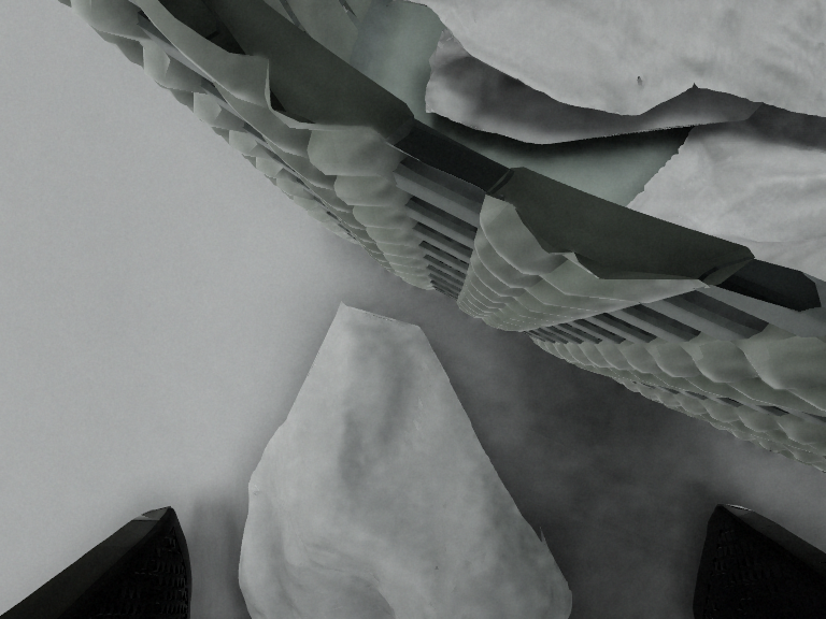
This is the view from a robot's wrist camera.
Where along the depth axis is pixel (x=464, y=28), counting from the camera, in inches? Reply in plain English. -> In this image, the depth of pixel (x=464, y=28) is roughly 2.9 in.
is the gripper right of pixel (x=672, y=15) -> No.
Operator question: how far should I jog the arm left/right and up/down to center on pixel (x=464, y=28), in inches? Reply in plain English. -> The lateral and vertical move bringing the gripper in line with pixel (x=464, y=28) is 0.1 in to the right and 3.0 in up.
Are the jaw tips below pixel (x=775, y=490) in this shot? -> Yes.
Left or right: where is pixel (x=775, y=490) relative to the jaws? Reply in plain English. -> From the hand's current position, pixel (x=775, y=490) is to the right.
